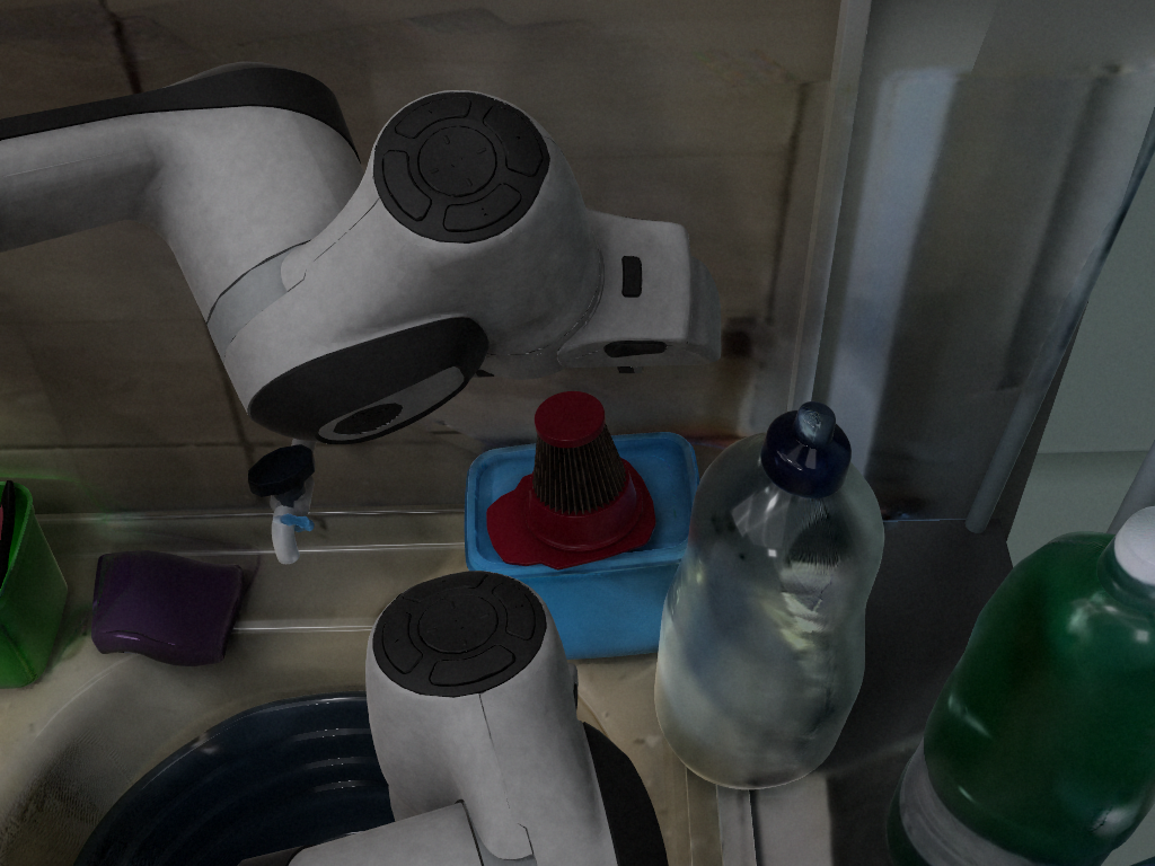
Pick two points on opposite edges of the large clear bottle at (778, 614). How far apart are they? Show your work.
Actual size ≈ 13.0 cm
Opposite edges: (665, 597), (864, 628)
Size in the image = √((864 - 665)² + (628 - 597)²) = 201 px
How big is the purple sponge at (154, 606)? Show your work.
Actual size ≈ 11.3 cm
Opposite edges: (93, 596), (236, 620)
Size in the image = √((236 - 93)² + (620 - 596)²) = 145 px
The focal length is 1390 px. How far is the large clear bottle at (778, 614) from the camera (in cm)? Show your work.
Distance = focal length × actual size / size in the image = 1390 × 13.0 / 201 = 89.9 cm
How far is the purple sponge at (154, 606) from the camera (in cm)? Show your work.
Distance = focal length × actual size / size in the image = 1390 × 11.3 / 145 = 108.3 cm
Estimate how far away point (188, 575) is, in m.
1.105
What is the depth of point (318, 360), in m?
0.584
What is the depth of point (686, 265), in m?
0.701
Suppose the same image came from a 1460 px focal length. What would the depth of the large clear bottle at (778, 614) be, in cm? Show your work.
Distance = focal length × actual size / size in the image = 1460 × 13.0 / 201 = 94.4 cm
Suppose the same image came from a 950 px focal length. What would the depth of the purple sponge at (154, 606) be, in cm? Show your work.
Distance = focal length × actual size / size in the image = 950 × 11.3 / 145 = 74.0 cm
